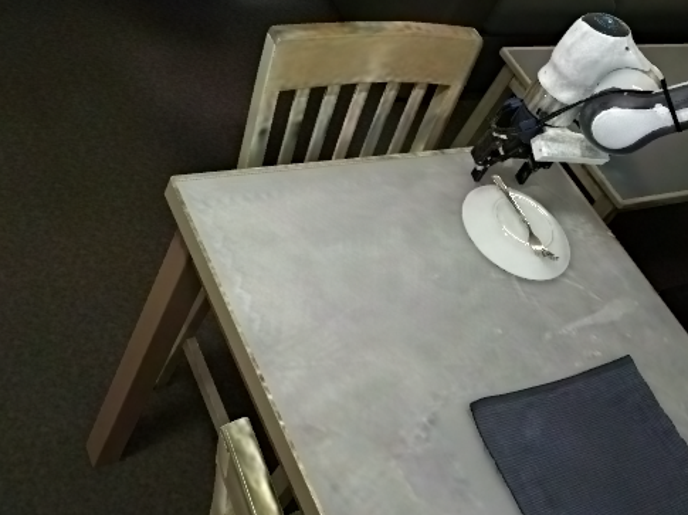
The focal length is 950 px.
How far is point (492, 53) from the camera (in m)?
2.951
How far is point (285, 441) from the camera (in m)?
1.135
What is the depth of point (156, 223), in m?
2.293
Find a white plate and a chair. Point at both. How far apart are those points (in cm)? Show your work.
White plate: at (497, 227), depth ≈ 150.9 cm
Chair: at (369, 60), depth ≈ 158.0 cm
Gap across the image ≈ 33.8 cm
Depth gap = 158.0 − 150.9 = 7.1 cm
Total distance = √(gap across the image² + depth gap²) = √(33.8² + 7.1²) = 34.5 cm
